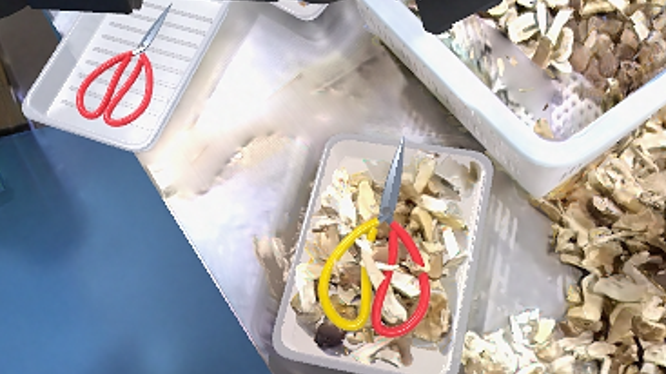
How far does the spot at pixel column 218, row 211 lie from the point of view of this shot? (Unit: millimetres) 943 mm, roughly.
How far does the spot at pixel column 207, row 82 lie from the point of view of this shot? (Unit: millimetres) 1025 mm, roughly.
How far does the spot at pixel column 322, row 53 lie from the point of view of this shot? (Unit: millimetres) 1020 mm, roughly.
How far does the spot at pixel column 345, row 291 lie from the point of view of this shot? (Unit: millimetres) 840 mm, roughly.
How far does the spot at pixel column 391, row 322 lie from the point of view of this shot? (Unit: millimetres) 823 mm, roughly.
How far does the spot at pixel column 487, row 227 lie from the point of view of this shot? (Unit: millimetres) 887 mm, roughly.
